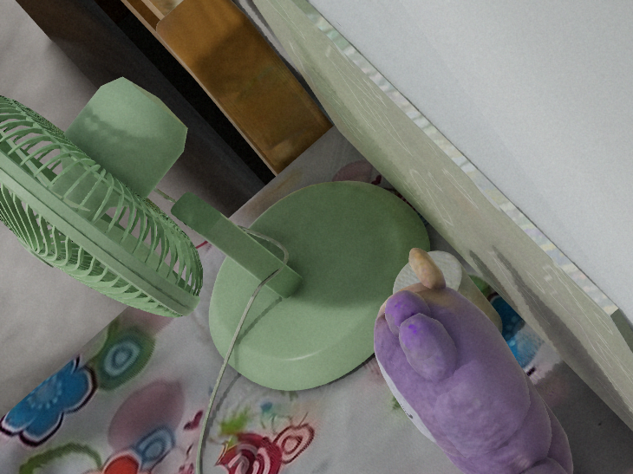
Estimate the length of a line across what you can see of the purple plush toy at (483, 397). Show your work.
Real size ≈ 8.1 cm
Opposite edges: (425, 436), (524, 371)
Size in pixels = √((524 − 425)² + (436 − 371)²) = 118 px
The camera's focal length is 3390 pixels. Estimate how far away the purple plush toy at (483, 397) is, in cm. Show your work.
Depth = focal length × real size / size in pixels = 3390 × 8.1 / 118 = 232.7 cm
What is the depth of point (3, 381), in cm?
303.6
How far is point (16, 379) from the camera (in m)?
3.025
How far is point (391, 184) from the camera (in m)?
2.643
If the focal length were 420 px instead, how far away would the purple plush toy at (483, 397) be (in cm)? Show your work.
Depth = focal length × real size / size in pixels = 420 × 8.1 / 118 = 28.8 cm
